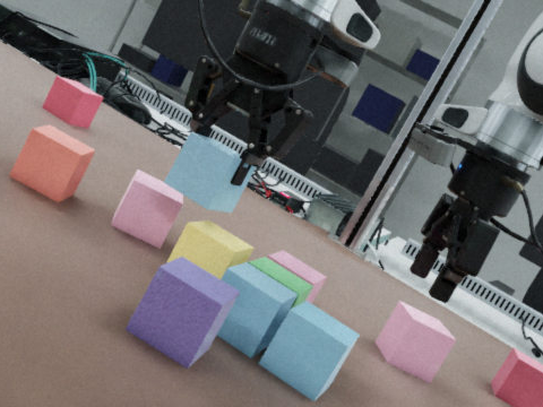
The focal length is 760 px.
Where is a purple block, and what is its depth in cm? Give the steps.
Pixel: (169, 303)
Edges: (158, 350), (205, 271)
Size in pixels = sqrt((205 - 158)^2 + (350 - 271)^2) = 92 px
True size: about 7.9 cm
Distance = focal length * true size / size in pixels = 760 * 7.9 / 92 = 65.3 cm
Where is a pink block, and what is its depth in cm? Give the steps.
Pixel: (404, 341)
Edges: (385, 325), (444, 359)
Size in pixels = sqrt((444 - 385)^2 + (359 - 325)^2) = 68 px
True size: about 8.1 cm
Distance = focal length * true size / size in pixels = 760 * 8.1 / 68 = 90.5 cm
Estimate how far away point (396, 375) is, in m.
0.869
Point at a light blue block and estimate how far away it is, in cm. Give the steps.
Pixel: (298, 344)
Edges: (277, 330), (339, 369)
Size in pixels = sqrt((339 - 277)^2 + (369 - 330)^2) = 73 px
True size: about 7.0 cm
Distance = focal length * true size / size in pixels = 760 * 7.0 / 73 = 72.9 cm
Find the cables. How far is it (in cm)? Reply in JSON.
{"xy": [60, 67], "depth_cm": 173.7}
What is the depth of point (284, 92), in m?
0.770
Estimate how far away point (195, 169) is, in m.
0.786
